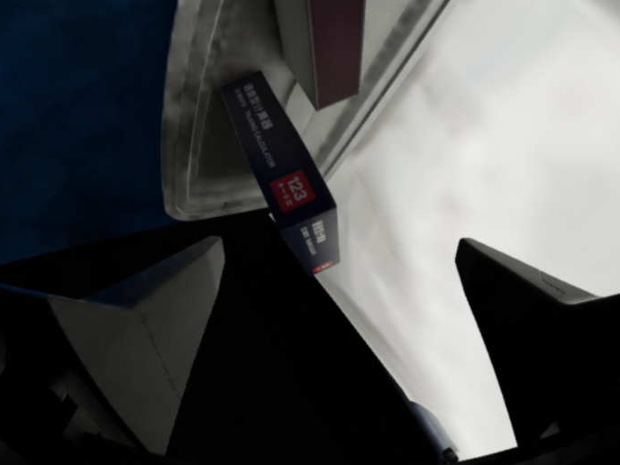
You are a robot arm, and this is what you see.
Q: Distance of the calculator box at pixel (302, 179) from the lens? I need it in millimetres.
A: 200 millimetres
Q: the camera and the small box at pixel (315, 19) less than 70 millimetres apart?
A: No
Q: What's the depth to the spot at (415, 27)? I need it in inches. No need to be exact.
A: 9 inches
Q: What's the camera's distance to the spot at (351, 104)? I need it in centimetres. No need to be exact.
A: 33 centimetres
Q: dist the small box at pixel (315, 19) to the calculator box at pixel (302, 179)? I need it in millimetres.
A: 99 millimetres
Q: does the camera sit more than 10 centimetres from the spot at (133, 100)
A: Yes
